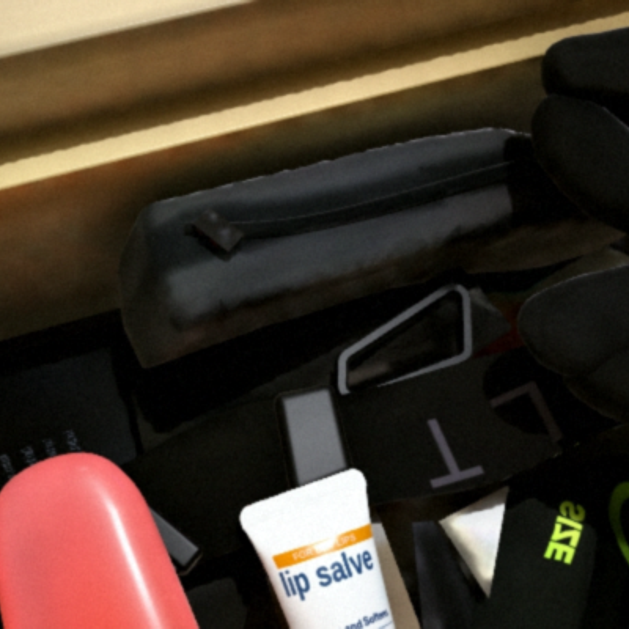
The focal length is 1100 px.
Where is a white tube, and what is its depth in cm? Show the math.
Location: (337, 543)
Edges: (265, 570), (375, 548)
Size in pixels = √((375 - 265)² + (570 - 548)²) = 112 px
Actual size ≈ 2.5 cm
Depth = focal length · actual size / size in pixels = 1100 · 2.5 / 112 = 24.6 cm
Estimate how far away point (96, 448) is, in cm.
27.5
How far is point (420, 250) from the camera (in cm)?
25.1
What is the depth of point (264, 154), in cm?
25.1
